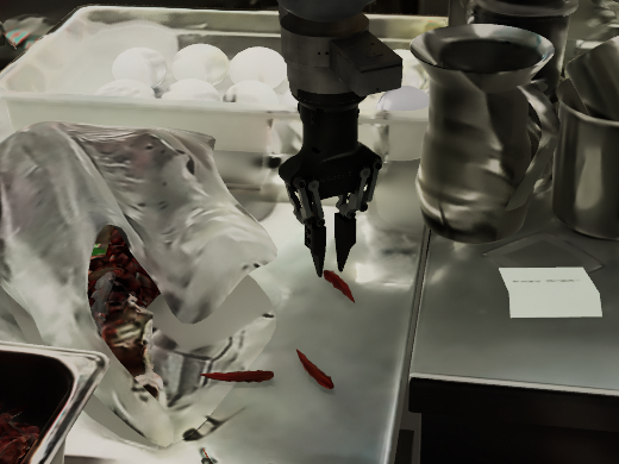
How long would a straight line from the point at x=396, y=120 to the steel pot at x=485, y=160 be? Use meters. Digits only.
0.210

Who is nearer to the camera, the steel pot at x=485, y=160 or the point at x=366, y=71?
point at x=366, y=71

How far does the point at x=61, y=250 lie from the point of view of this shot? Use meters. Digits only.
0.866

